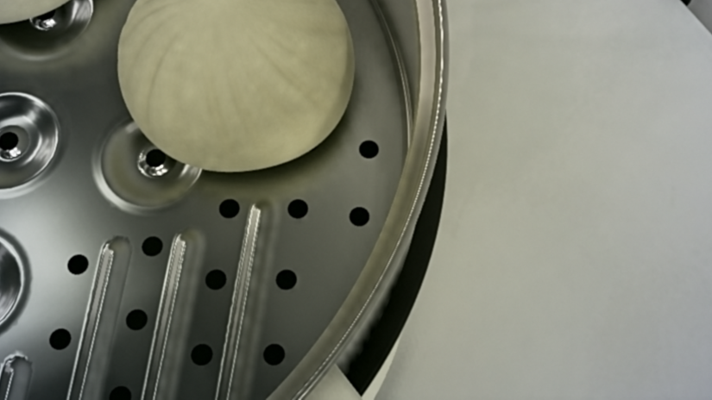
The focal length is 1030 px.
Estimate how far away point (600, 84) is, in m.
0.525
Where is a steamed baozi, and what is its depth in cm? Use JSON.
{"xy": [273, 49], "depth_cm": 31.7}
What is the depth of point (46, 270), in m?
0.337
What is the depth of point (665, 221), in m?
0.498
